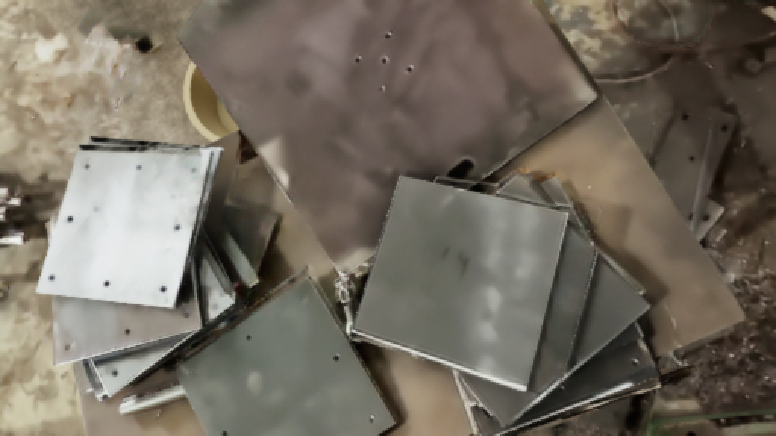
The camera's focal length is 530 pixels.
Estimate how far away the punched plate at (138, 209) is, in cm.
41.6
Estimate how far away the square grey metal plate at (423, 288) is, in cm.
36.9
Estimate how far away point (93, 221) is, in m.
0.418
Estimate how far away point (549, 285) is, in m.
0.355
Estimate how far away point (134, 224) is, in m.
0.410
